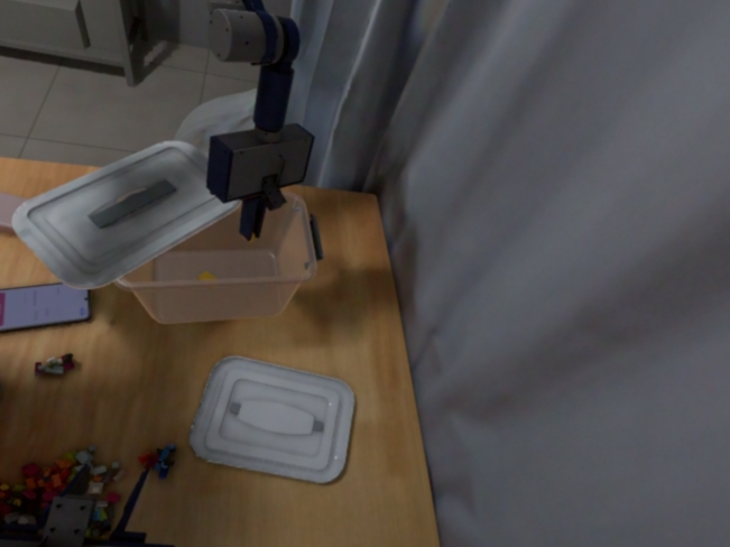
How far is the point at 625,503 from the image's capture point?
35.3 centimetres

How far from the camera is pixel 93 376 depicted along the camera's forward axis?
75.5cm

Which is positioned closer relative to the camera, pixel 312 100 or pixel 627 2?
pixel 627 2

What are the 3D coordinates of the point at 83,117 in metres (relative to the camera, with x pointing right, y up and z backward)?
(-1.180, 0.656, -1.993)

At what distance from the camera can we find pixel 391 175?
1.069 m

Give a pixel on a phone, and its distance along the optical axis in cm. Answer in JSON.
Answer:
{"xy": [6, 317], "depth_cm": 76.1}

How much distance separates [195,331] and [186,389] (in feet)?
0.352

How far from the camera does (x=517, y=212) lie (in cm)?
51.1

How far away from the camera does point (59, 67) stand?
211.2 centimetres

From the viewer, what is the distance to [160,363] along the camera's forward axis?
2.597 feet

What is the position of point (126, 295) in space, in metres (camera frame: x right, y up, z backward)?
(-0.426, -0.039, -0.842)

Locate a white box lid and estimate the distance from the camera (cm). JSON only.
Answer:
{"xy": [249, 396], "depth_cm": 79.6}

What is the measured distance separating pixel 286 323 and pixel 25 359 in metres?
0.415

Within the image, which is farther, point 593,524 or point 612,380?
point 612,380

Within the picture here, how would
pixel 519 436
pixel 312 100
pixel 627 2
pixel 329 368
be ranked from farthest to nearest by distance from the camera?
pixel 312 100, pixel 329 368, pixel 519 436, pixel 627 2

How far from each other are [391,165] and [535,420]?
67.8 centimetres

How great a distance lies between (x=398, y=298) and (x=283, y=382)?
31.1cm

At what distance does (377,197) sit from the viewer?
116.3 cm

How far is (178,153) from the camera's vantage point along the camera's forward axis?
84.3cm
